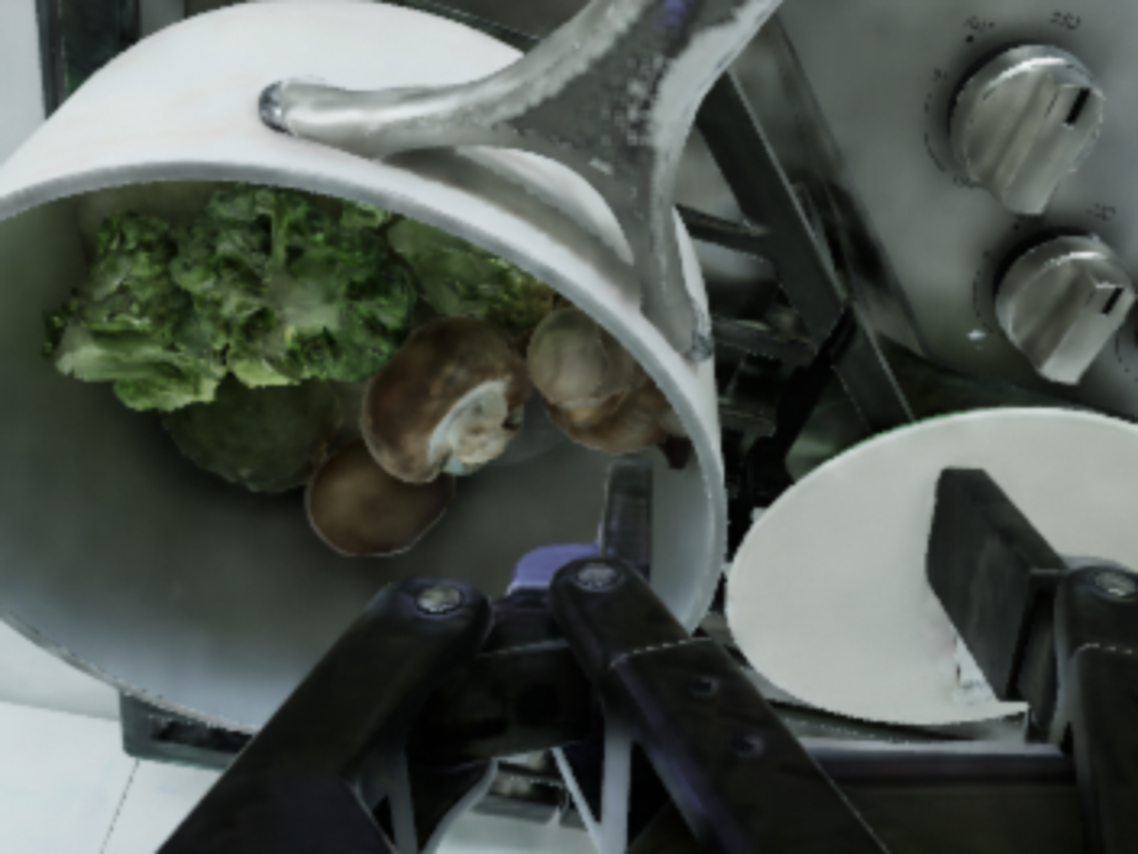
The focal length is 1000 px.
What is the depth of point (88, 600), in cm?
29.3
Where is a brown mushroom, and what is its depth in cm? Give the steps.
Pixel: (431, 431)
Edges: (387, 468), (510, 335)
Span in pixels = √((510 − 387)² + (468 − 335)²) = 181 px
Actual span ≈ 5.5 cm
Depth = focal length × actual span ÷ span in pixels = 1000 × 5.5 ÷ 181 = 30.4 cm
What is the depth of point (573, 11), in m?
0.324
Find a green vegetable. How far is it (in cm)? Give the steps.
Pixel: (143, 370)
Edges: (97, 226), (146, 406)
Span in pixels = √((146 − 97)² + (406 − 226)²) = 187 px
Actual span ≈ 5.2 cm
Depth = focal length × actual span ÷ span in pixels = 1000 × 5.2 ÷ 187 = 27.8 cm
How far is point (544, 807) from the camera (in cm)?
58.1
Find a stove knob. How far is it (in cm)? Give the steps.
Pixel: (1065, 289)
Edges: (1021, 258), (1105, 342)
Span in pixels = √((1105 − 1021)² + (342 − 258)²) = 119 px
Actual span ≈ 3.9 cm
Depth = focal length × actual span ÷ span in pixels = 1000 × 3.9 ÷ 119 = 32.8 cm
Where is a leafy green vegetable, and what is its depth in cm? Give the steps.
Pixel: (321, 279)
Edges: (249, 384), (329, 217)
Span in pixels = √((329 − 249)² + (384 − 217)²) = 185 px
Actual span ≈ 5.3 cm
Depth = focal length × actual span ÷ span in pixels = 1000 × 5.3 ÷ 185 = 28.6 cm
